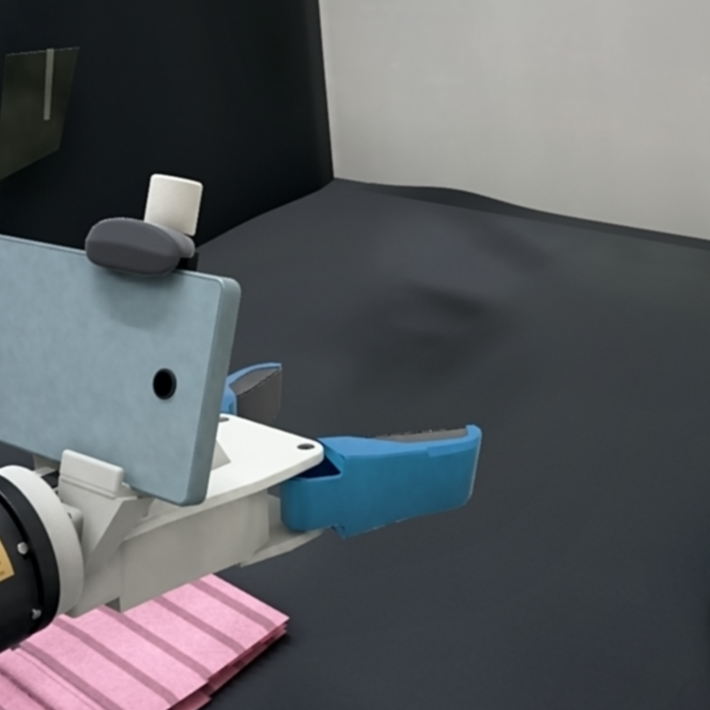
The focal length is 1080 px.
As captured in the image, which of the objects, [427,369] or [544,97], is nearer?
[427,369]

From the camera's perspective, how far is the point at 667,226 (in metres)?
1.294

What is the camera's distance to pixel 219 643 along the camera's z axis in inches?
25.54

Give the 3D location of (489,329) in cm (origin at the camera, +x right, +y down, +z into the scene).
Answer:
(13.5, -2.6, 107.6)

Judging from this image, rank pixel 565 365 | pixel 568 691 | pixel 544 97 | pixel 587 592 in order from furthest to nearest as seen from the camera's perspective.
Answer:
pixel 544 97
pixel 565 365
pixel 587 592
pixel 568 691

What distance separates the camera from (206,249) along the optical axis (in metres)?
1.350

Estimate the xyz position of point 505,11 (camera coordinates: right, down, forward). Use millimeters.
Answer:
(186, -425, 1326)

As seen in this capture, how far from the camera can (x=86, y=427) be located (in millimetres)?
365

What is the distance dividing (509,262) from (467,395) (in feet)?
1.097

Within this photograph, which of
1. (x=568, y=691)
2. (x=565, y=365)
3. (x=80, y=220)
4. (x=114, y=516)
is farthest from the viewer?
(x=80, y=220)

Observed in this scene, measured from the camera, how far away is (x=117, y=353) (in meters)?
0.358

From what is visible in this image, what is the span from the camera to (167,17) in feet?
4.094

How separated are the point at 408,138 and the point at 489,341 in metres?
0.534

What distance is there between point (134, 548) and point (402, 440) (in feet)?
0.419

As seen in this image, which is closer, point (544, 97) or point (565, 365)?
point (565, 365)

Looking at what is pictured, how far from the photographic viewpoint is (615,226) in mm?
1329

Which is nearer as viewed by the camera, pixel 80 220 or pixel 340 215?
pixel 80 220

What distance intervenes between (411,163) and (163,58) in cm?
40.1

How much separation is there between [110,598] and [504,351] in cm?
69.7

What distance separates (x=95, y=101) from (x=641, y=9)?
621 mm

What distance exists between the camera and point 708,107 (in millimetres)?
1206

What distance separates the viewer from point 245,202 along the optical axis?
1.435 metres

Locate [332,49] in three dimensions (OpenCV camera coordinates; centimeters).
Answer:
(-3.2, -43.2, 152.4)
